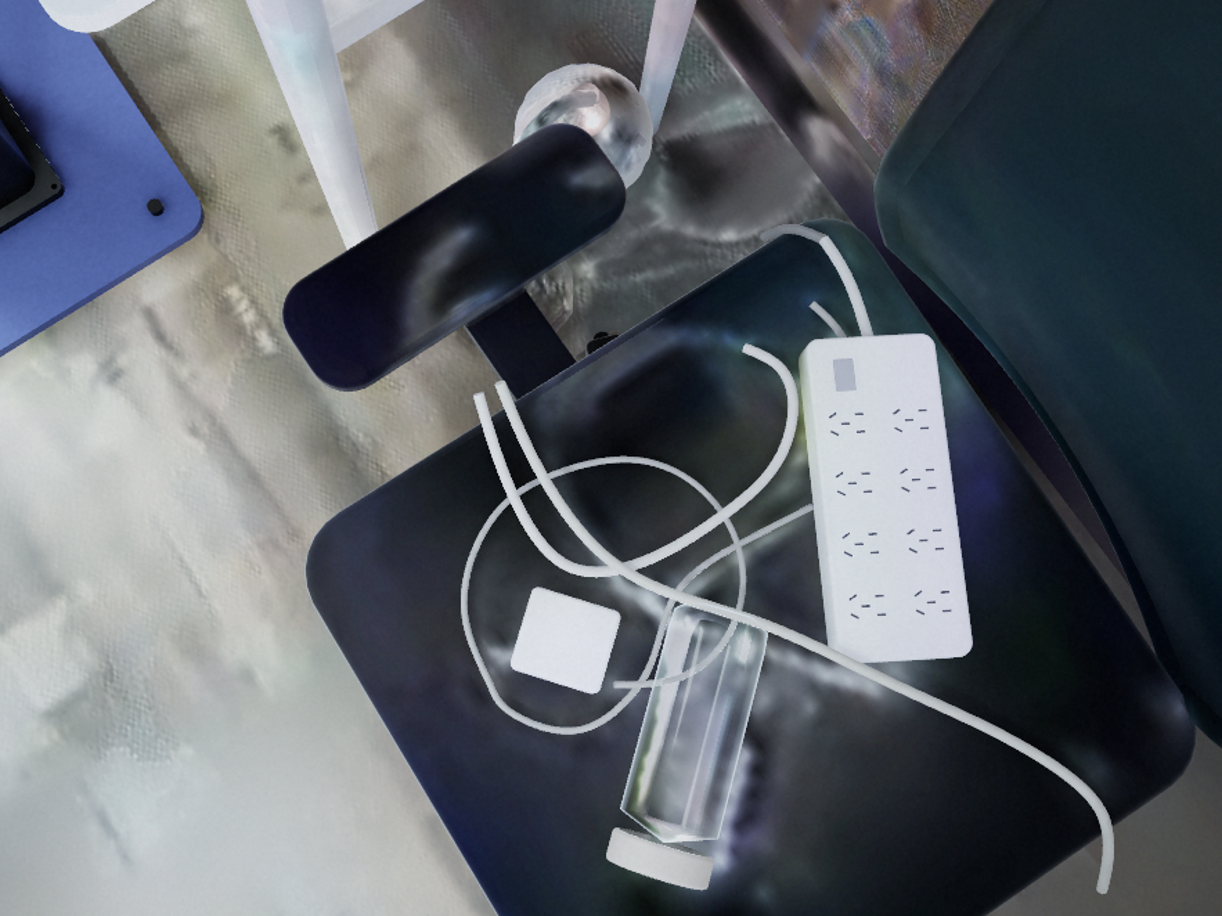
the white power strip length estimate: 21.9 cm
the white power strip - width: 9.2 cm
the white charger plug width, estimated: 6.1 cm
